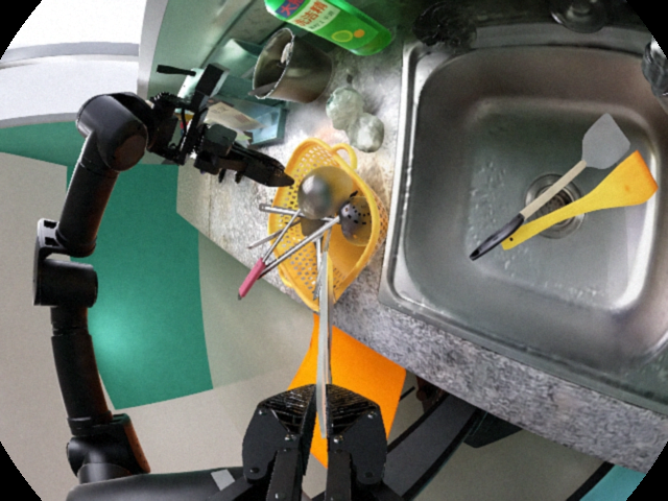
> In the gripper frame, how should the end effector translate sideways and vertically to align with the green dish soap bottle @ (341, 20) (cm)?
right by 1.9 cm / up by 42.4 cm
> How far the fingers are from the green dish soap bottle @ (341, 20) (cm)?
43.7 cm
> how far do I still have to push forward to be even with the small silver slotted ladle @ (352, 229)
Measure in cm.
19.4 cm
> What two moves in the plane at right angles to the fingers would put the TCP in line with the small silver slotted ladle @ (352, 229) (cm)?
right by 3.3 cm / up by 12.7 cm
